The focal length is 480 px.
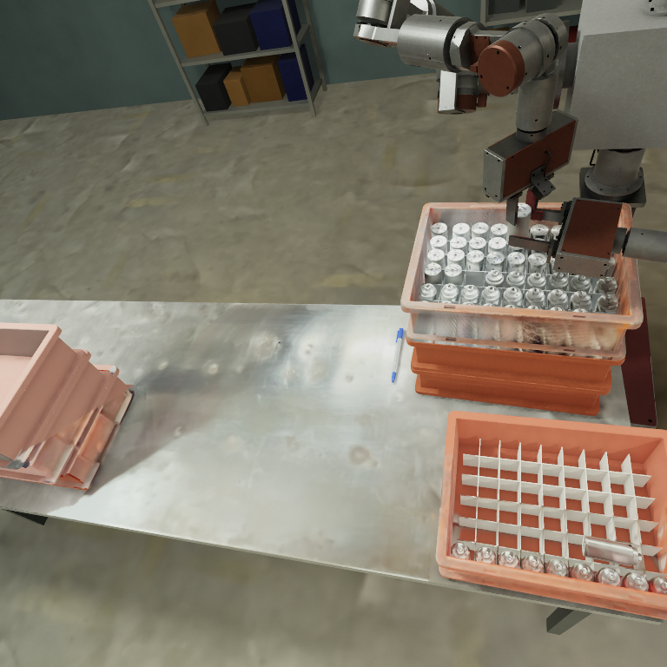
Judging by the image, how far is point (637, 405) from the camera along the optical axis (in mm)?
1694

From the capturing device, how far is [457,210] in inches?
45.52

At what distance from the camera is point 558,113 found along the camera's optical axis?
2.586 feet

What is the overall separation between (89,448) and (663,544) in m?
1.384

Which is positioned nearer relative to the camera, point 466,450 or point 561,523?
point 561,523

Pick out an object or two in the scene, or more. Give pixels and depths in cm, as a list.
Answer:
- white divider grid (471,500): 107.0 cm

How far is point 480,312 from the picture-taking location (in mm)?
955

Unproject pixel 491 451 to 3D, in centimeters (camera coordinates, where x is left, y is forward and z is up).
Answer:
(-38.2, 116.5, -28.3)

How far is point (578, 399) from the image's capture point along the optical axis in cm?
113.7

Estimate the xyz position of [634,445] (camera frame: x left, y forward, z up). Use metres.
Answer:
(-0.638, 1.025, -0.238)

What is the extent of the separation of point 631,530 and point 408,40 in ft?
3.341

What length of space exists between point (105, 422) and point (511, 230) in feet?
3.921

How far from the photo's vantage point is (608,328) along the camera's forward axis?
0.920 meters

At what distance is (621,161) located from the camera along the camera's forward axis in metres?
1.178

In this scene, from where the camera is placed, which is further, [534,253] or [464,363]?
[464,363]

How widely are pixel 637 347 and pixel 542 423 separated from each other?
1.050m

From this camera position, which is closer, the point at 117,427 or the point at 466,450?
the point at 466,450

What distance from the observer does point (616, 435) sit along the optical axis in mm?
1007
